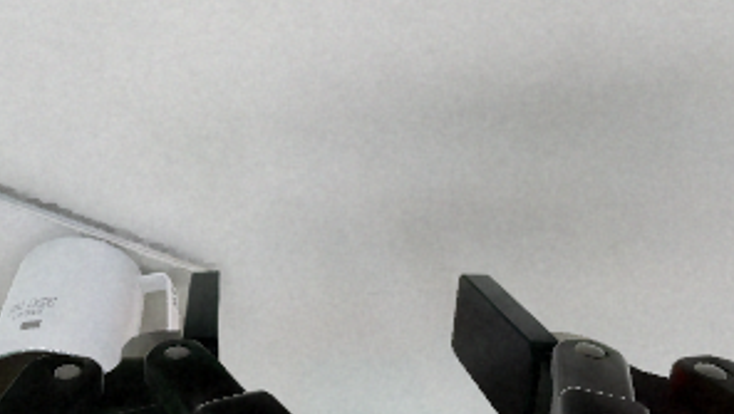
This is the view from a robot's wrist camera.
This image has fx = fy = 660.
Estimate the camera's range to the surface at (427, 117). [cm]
41.0 centimeters.
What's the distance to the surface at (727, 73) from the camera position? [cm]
42.4 centimeters.
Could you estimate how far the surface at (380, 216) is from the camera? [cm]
45.0 centimeters.
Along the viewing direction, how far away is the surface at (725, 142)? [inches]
17.9 inches.
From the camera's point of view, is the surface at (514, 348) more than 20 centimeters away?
No.
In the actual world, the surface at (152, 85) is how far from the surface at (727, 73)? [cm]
32.7 centimeters.
